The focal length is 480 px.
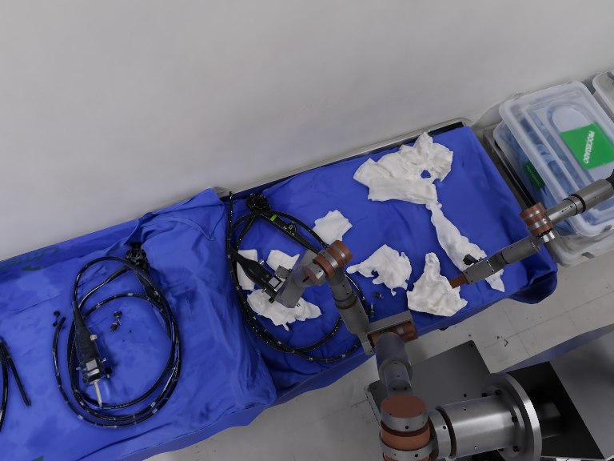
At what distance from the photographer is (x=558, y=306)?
2428 mm

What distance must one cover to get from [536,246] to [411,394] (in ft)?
1.99

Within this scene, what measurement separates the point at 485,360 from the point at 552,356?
1.44 metres

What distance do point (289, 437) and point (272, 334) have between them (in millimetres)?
906

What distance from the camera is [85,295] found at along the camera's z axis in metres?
1.40

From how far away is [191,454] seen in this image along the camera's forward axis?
2011 millimetres

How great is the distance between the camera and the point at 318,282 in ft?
3.42

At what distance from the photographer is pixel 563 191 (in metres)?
1.54

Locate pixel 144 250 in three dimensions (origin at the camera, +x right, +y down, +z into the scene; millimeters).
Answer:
(-492, 62, 1460)

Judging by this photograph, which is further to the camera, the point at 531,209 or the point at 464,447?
the point at 531,209

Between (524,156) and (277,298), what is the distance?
104.3 cm

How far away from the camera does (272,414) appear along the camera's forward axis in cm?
210.1

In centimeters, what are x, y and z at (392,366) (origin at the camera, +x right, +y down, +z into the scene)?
(17.8, 28.4, 100.8)

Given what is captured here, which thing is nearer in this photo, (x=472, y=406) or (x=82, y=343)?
(x=472, y=406)

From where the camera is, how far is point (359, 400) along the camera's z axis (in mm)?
2158

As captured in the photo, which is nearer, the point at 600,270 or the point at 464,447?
the point at 464,447

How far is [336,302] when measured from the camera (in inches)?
44.38

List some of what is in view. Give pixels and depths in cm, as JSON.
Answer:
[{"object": "black endoscope connector cord", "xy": [137, 401], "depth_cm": 130.0}, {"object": "black endoscope insertion hose", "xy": [56, 334], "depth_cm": 135.1}, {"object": "crumpled gauze", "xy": [393, 270], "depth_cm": 150.1}]
